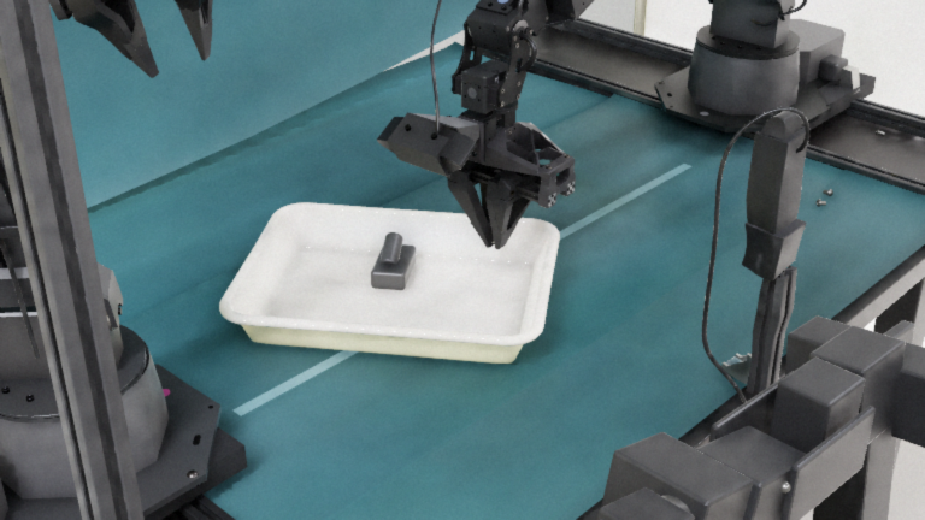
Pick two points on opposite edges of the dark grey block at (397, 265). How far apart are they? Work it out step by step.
True size ≈ 3.6 cm
Edge pixels: (378, 257), (411, 271)
Size in the image = √((411 − 378)² + (271 − 257)²) = 36 px
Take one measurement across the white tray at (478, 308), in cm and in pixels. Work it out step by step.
True size ≈ 29.1 cm
Edge pixels: (241, 268), (548, 293)
Size in the image = √((548 − 241)² + (293 − 268)²) = 308 px
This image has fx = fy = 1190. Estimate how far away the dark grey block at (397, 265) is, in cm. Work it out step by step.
Depth = focal length × true size ÷ size in the image = 1190 × 3.6 ÷ 36 = 119.0 cm
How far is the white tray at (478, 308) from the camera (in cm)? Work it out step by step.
Depth = focal length × true size ÷ size in the image = 1190 × 29.1 ÷ 308 = 112.4 cm
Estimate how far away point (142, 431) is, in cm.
87.2
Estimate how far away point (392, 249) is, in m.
1.169
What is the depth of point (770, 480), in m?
0.519
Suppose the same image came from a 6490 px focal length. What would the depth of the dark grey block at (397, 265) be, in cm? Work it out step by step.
Depth = focal length × true size ÷ size in the image = 6490 × 3.6 ÷ 36 = 649.0 cm
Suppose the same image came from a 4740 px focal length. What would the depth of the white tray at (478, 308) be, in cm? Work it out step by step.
Depth = focal length × true size ÷ size in the image = 4740 × 29.1 ÷ 308 = 447.8 cm
